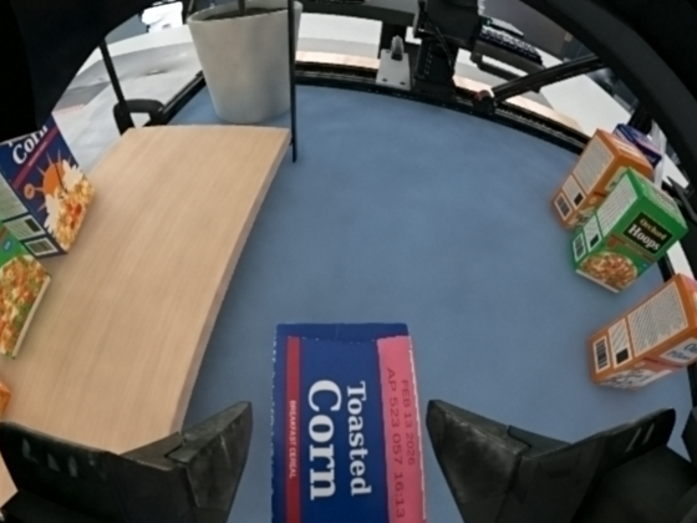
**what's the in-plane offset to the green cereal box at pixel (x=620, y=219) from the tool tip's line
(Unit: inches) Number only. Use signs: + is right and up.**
(10.2, 3.8)

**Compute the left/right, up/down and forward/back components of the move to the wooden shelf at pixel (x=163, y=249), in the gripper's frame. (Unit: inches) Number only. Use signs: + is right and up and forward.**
(-4.6, 2.3, 4.5)

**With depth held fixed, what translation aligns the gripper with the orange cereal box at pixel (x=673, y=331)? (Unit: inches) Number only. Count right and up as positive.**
(9.3, 0.6)

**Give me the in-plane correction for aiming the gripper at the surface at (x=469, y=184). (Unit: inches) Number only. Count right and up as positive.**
(6.3, 5.2)

